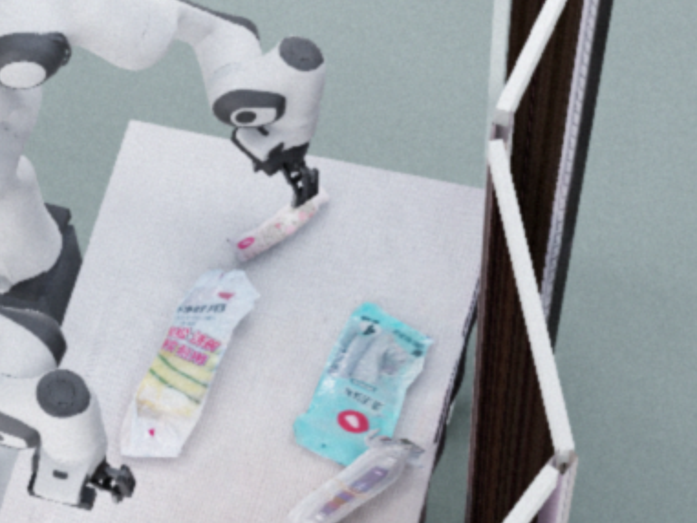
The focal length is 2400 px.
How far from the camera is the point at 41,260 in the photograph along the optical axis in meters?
3.900

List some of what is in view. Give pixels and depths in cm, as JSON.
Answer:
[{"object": "white tube", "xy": [255, 240], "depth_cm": 394.4}]

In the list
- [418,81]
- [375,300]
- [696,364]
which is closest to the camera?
[375,300]

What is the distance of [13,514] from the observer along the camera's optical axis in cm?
373.6

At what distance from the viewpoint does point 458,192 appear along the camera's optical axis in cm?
400.3

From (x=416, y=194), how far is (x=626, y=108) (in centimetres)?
99.4

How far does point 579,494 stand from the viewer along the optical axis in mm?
4462

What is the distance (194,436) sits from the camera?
3796 mm

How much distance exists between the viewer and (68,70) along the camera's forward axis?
194.39 inches

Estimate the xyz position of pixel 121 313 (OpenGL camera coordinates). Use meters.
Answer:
(-0.370, -0.085, -3.904)

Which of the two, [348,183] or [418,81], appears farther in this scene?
[418,81]

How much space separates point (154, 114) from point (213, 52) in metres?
1.286

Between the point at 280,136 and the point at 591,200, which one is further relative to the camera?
the point at 591,200

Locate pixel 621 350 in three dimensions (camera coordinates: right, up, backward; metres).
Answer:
(0.521, -0.170, -4.605)

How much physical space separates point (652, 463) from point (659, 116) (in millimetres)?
767

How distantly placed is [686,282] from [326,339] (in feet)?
3.475

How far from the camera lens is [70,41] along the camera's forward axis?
336.7 cm

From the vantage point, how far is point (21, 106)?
11.773 ft
